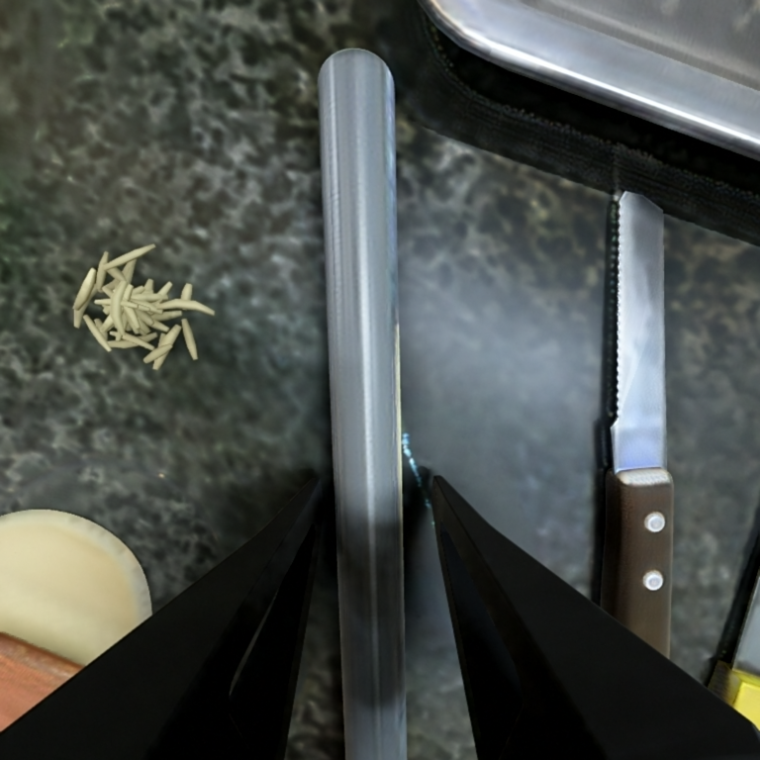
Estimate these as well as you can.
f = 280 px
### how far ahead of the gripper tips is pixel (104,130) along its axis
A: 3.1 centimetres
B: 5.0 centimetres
B

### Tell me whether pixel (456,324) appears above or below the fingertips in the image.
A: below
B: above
B

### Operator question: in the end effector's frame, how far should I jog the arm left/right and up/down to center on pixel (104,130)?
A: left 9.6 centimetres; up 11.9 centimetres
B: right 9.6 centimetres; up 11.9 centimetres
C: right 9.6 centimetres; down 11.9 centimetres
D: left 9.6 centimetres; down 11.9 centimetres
A

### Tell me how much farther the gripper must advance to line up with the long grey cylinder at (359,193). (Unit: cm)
1.5 centimetres

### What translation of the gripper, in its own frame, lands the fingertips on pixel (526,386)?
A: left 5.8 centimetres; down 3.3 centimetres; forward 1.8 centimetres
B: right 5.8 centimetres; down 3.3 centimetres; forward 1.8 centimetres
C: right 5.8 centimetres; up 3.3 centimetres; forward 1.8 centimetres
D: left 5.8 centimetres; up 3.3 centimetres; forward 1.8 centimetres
C

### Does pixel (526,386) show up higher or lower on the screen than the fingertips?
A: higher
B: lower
A

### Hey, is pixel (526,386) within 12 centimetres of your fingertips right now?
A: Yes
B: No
A

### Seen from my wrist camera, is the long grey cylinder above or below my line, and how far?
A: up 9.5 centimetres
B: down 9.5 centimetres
A

